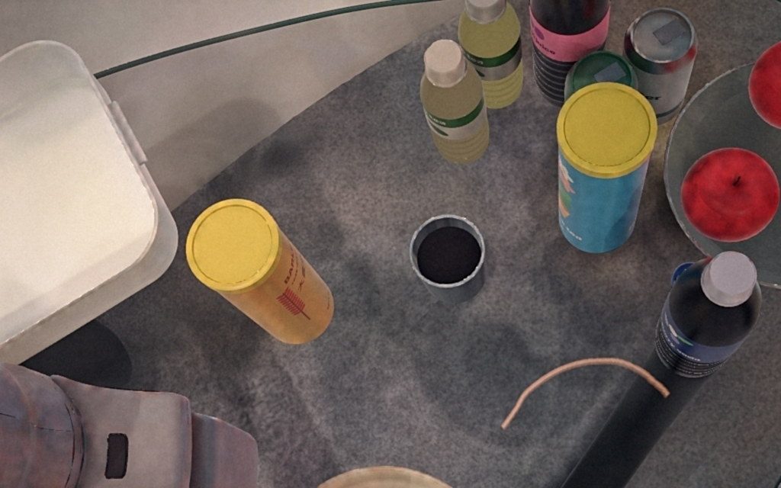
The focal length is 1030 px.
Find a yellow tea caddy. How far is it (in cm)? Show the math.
Location: (278, 287)
Edge pixels: (232, 303), (292, 243)
Span in the image = √((292 − 232)² + (303 − 243)²) = 85 px
Real span ≈ 6.3 cm
Distance from the camera = focal length × real span / span in the image = 1030 × 6.3 / 85 = 76.3 cm
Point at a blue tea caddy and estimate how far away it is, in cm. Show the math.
Location: (592, 142)
Edge pixels: (558, 167), (647, 167)
Span in the image = 647 − 558 = 89 px
Real span ≈ 6.5 cm
Distance from the camera = focal length × real span / span in the image = 1030 × 6.5 / 89 = 75.2 cm
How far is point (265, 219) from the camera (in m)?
0.735
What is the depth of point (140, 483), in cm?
49.6
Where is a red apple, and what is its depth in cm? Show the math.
Location: (726, 191)
Edge pixels: (730, 147), (730, 241)
Span in the image = 241 − 147 = 94 px
Real span ≈ 7.5 cm
Distance from the camera = focal length × real span / span in the image = 1030 × 7.5 / 94 = 82.2 cm
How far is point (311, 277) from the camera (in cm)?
83.3
